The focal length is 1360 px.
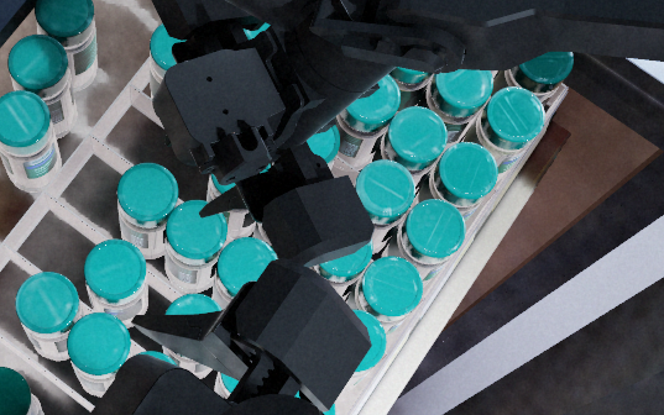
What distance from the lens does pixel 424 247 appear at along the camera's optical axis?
3.027 feet

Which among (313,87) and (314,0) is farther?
(313,87)

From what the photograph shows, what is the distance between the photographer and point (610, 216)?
122.2 cm

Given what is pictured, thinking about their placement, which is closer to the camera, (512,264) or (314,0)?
(314,0)

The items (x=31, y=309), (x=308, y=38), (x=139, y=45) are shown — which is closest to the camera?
(x=308, y=38)

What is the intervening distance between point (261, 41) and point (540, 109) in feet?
0.967

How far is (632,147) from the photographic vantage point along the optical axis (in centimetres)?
112.1

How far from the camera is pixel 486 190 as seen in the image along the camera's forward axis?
36.93 inches

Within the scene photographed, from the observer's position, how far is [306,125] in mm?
748

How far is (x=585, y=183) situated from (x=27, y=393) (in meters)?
0.575

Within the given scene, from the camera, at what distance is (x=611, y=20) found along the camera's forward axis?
0.604m

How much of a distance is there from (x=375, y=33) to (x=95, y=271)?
33.2 centimetres

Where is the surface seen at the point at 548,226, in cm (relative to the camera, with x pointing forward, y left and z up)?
(136.4, -21.4, -1.9)

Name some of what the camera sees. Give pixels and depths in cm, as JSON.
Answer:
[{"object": "green topped spice jar", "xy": [63, 5], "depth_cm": 94.1}]

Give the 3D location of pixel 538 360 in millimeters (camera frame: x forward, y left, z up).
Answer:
(1626, -243, -180)

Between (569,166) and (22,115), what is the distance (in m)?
0.519

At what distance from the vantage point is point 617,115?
105.6 centimetres

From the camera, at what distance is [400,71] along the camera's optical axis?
0.957m
